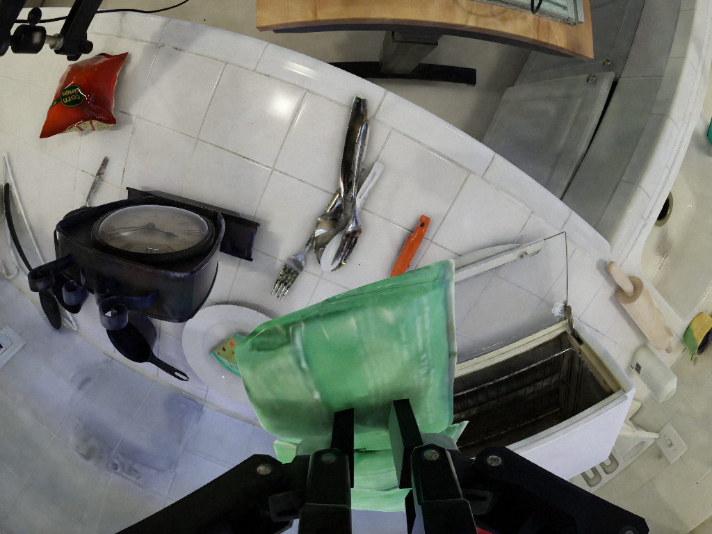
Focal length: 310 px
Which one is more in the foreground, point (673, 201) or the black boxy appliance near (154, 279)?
The closer one is the black boxy appliance near (154, 279).
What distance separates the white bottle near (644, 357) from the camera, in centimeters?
The white bottle near (644, 357) sits about 47.6 centimeters away.
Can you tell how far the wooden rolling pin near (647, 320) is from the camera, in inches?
The wooden rolling pin near (647, 320) sits about 15.9 inches away.
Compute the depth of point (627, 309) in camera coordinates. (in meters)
Roughly 0.416 meters.
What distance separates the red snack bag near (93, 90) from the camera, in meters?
Maybe 0.249 meters.
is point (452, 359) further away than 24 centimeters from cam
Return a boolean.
False
